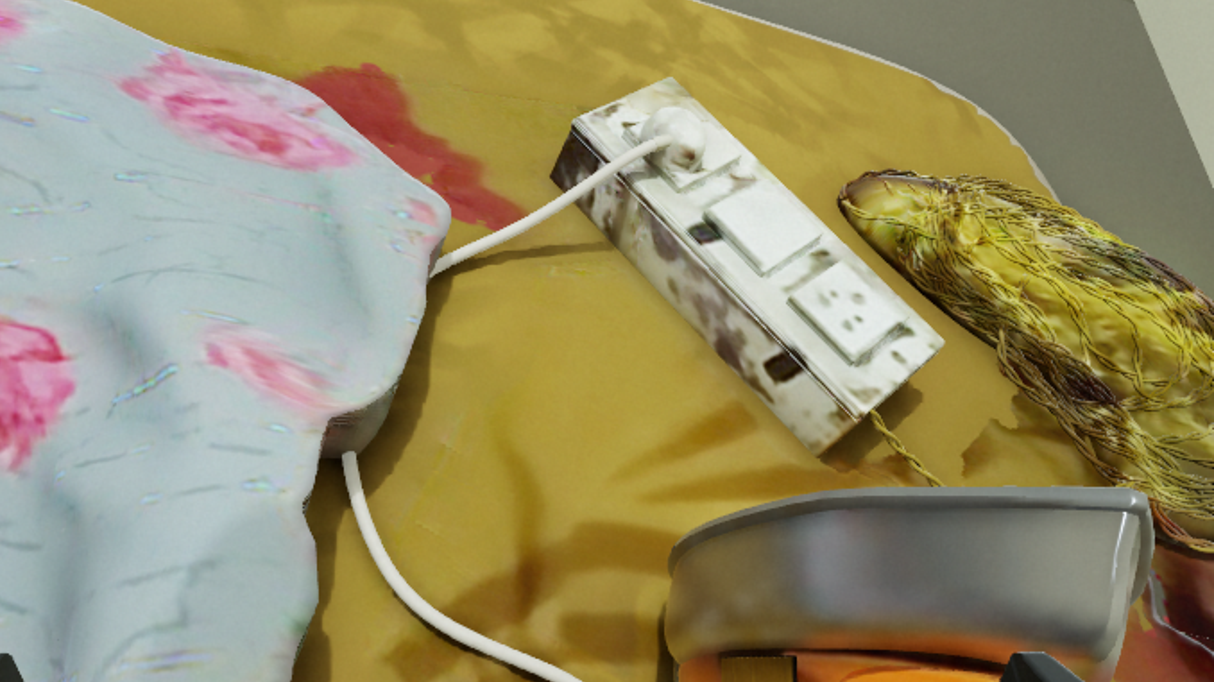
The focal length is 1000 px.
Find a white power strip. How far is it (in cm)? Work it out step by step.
Pixel: (697, 256)
Endpoints: (601, 106), (882, 402)
Span in the image = √((882 − 601)² + (402 − 106)²) = 408 px
Physical span ≈ 21.6 cm
Depth = focal length × physical span ÷ span in the image = 1000 × 21.6 ÷ 408 = 52.9 cm
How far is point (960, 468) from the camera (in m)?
0.537
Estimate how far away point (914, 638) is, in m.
0.257
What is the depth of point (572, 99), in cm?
61.4
